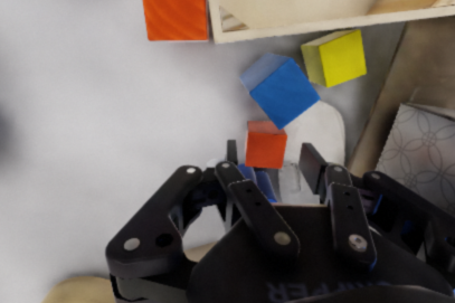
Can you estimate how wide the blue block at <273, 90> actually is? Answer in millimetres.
29
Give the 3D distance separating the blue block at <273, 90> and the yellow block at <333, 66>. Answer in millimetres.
57
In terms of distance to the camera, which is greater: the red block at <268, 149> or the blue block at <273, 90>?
red block
